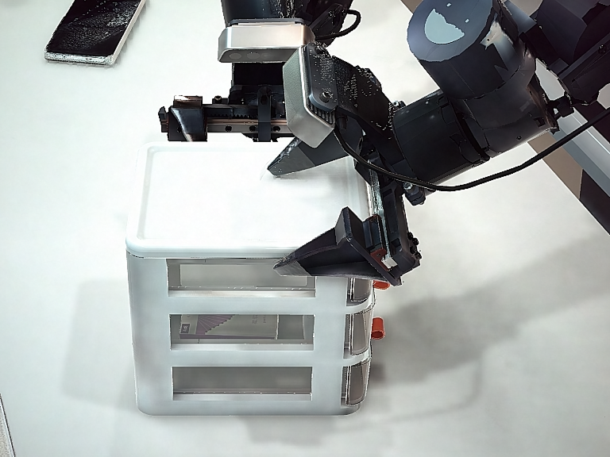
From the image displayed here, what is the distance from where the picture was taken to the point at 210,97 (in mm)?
1356

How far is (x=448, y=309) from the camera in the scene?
3.566 ft

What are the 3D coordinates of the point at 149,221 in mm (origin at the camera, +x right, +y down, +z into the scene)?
(-109, -5, 912)

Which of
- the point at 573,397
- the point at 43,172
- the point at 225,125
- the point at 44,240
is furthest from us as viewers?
the point at 43,172

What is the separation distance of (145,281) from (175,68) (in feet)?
1.79

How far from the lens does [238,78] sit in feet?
3.53

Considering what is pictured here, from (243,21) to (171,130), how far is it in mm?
113

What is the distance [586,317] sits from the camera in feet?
3.55

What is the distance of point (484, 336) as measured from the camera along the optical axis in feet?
3.48

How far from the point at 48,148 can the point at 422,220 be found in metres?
0.37

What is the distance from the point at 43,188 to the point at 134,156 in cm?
9.8

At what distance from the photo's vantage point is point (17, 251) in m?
1.14

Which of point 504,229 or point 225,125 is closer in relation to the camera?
point 225,125

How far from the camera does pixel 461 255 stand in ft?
3.77

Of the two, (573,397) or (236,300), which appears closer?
(236,300)

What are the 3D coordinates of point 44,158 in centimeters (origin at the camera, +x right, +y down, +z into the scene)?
(-25.1, -6.8, 125.6)

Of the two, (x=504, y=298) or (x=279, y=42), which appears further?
(x=504, y=298)

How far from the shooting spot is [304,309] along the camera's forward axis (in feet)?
3.02

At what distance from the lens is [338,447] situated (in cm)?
95.6

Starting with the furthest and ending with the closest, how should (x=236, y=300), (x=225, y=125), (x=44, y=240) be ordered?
(x=44, y=240) > (x=225, y=125) > (x=236, y=300)

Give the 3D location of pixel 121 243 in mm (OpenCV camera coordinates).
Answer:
(-162, 14, 1149)

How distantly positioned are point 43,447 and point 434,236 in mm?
408

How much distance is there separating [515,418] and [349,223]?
249 millimetres
